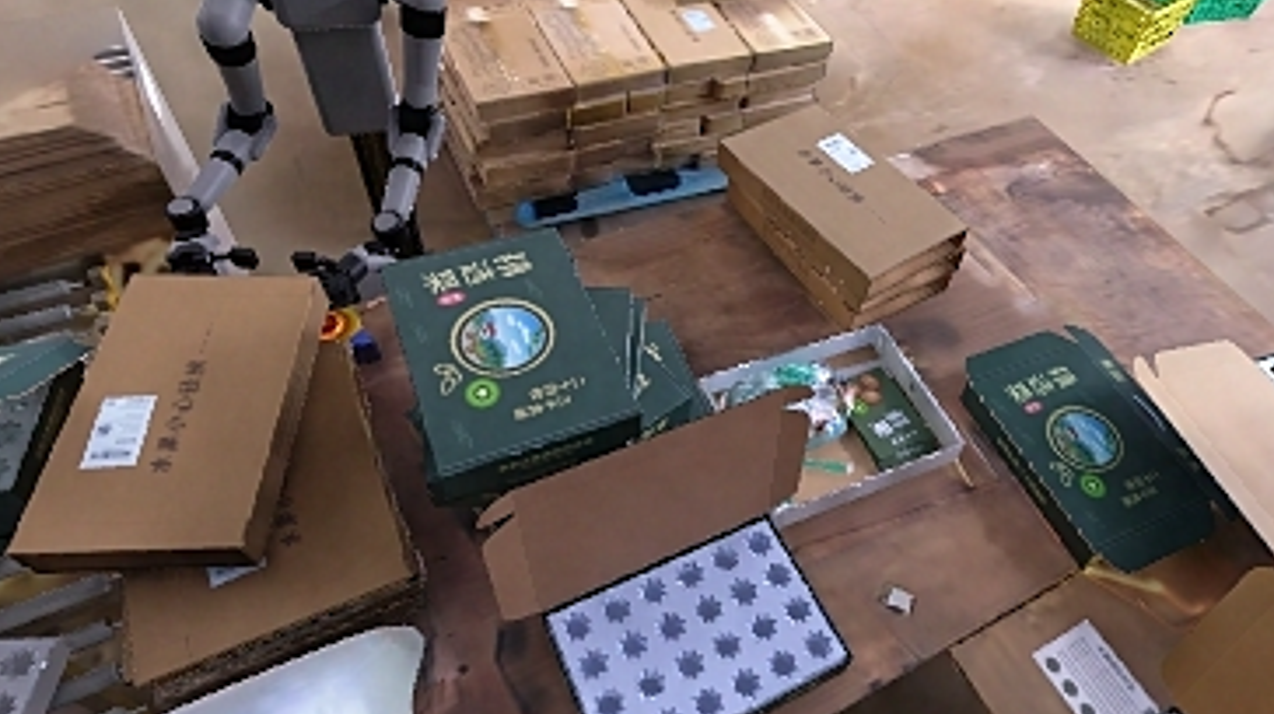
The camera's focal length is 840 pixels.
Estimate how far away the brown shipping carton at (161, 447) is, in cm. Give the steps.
Actual size ≈ 52.7 cm
Edge pixels: (130, 569), (207, 276)
Apparent size = √((207 - 130)² + (569 - 276)²) = 303 px
Depth = focal length × actual size / apparent size = 840 × 52.7 / 303 = 146.1 cm
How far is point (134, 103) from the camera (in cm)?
188.6
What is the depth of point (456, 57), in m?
2.700
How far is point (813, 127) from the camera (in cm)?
206.9
